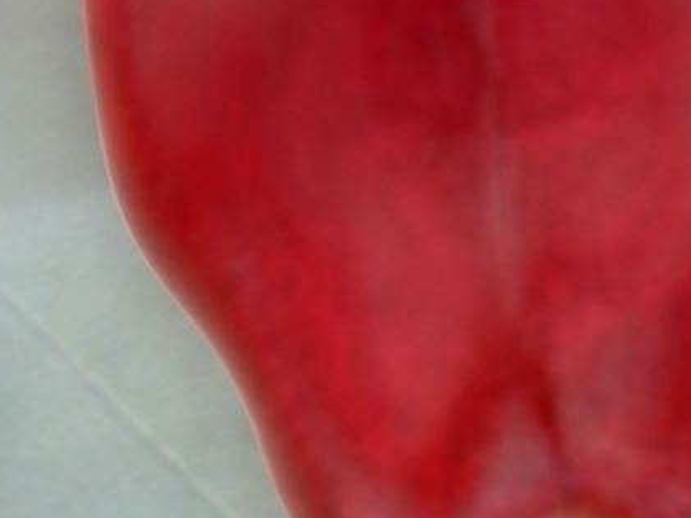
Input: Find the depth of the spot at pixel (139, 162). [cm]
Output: 9.5 cm
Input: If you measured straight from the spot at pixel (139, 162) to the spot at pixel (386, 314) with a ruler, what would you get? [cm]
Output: 2.0 cm
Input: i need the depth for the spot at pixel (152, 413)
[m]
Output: 0.167 m
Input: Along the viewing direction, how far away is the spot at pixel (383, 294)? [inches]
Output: 3.6 in
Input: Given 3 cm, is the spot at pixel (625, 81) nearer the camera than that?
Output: No
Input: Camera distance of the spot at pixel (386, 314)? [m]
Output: 0.092 m
